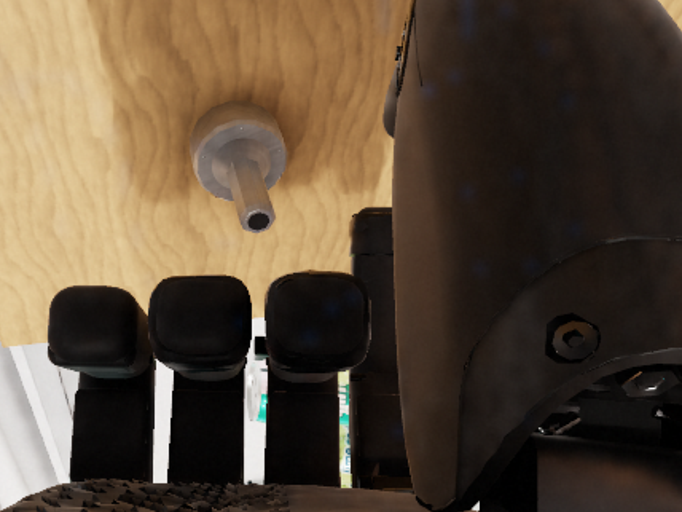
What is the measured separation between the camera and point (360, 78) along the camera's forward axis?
204 millimetres

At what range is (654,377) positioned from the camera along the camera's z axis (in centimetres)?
5.0

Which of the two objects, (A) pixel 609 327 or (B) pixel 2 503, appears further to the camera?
(B) pixel 2 503

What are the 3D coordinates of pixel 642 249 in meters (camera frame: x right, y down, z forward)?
(0.020, 0.000, 0.045)

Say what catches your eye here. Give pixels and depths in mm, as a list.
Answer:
- round grey metal fitting [228,163]: 190 mm

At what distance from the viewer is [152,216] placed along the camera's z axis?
0.704 feet

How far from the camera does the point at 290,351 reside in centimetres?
9.5

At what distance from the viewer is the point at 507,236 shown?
0.050 metres

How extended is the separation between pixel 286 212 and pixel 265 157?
3.9 cm

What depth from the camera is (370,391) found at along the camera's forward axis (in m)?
0.155

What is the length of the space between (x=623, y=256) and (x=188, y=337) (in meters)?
0.067

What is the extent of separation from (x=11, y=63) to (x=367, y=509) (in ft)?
0.492

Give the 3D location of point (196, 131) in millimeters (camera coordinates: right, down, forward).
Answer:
(-44, -38, 194)

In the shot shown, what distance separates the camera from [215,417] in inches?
5.12

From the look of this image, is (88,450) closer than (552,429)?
No

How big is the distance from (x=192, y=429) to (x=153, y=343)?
0.039 meters

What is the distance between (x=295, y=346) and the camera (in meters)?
0.095

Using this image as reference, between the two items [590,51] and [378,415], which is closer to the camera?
[590,51]
